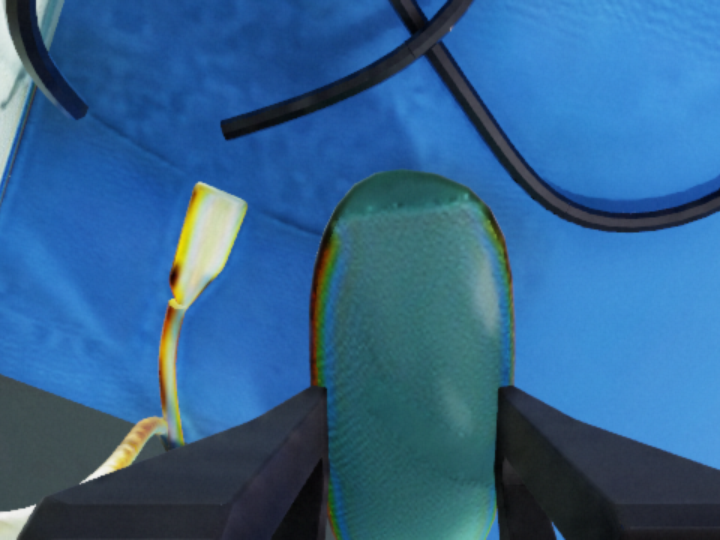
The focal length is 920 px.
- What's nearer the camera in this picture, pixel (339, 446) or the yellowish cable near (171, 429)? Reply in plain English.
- Of the two, pixel (339, 446) and the yellowish cable near (171, 429), the one nearest the camera is pixel (339, 446).
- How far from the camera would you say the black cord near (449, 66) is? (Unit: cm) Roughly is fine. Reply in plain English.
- Looking through the camera, the black cord near (449, 66) is about 16 cm away.
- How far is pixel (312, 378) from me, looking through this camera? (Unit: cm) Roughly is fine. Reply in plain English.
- From the lens, pixel (312, 378) is about 16 cm away.
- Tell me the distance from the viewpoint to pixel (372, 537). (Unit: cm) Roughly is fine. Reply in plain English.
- Along the camera's viewing axis, pixel (372, 537) is 16 cm out.
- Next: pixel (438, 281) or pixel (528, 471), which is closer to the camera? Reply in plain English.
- Of pixel (438, 281) and pixel (528, 471), the camera is closer to pixel (528, 471).
